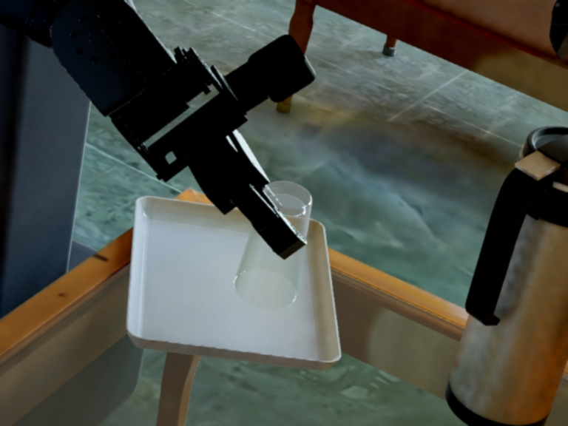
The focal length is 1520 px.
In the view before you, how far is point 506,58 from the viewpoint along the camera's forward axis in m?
2.574

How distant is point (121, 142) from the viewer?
2669 mm

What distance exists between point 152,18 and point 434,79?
60.0 centimetres

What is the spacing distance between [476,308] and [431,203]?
128.4 centimetres

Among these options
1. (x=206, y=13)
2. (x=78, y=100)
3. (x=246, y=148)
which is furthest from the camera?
(x=206, y=13)

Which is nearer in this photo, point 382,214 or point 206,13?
point 382,214

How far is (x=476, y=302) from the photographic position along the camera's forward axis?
1414 millimetres

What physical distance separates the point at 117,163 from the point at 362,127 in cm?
53.3

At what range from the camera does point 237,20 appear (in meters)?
3.227

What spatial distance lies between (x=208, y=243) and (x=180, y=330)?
177mm

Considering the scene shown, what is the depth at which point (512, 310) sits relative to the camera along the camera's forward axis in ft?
4.726

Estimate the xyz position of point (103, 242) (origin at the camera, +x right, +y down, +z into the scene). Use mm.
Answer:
(-284, 47, 2377)

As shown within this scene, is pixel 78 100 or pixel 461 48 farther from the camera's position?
pixel 461 48

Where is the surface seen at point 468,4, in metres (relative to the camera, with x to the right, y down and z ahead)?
(0.317, -0.357, 2.602)

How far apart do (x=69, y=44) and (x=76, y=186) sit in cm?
42.5

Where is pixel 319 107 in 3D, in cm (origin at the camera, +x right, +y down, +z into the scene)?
(7.0, -20.4, 293.9)

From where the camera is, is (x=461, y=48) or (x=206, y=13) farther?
(x=206, y=13)

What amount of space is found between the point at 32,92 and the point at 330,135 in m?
1.394

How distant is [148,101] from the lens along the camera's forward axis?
4.383ft

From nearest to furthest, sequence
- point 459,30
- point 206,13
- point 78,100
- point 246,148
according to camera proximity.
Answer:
point 246,148, point 78,100, point 459,30, point 206,13

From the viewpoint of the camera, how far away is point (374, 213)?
2.622m

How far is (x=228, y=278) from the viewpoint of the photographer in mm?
1658

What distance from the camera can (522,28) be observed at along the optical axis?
8.406ft
